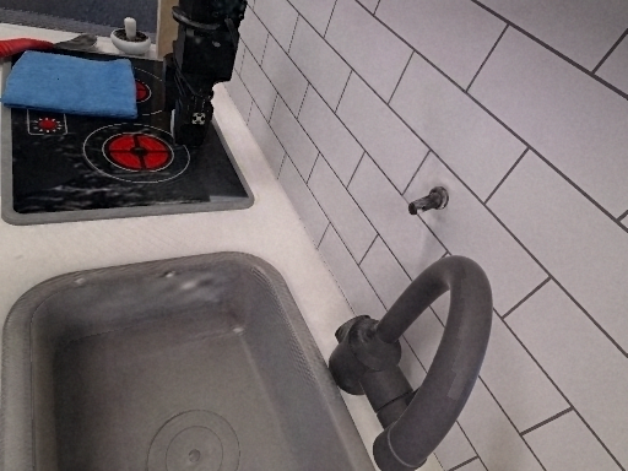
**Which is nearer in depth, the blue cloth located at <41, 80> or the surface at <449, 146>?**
surface at <449, 146>

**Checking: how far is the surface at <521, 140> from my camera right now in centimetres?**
19

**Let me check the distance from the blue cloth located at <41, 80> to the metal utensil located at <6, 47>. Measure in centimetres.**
6

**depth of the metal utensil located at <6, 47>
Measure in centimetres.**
40

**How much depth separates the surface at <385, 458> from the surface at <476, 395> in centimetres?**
7

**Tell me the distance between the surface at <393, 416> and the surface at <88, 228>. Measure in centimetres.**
25

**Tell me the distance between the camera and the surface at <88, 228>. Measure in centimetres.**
30

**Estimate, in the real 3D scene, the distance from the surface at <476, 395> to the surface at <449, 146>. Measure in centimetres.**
15

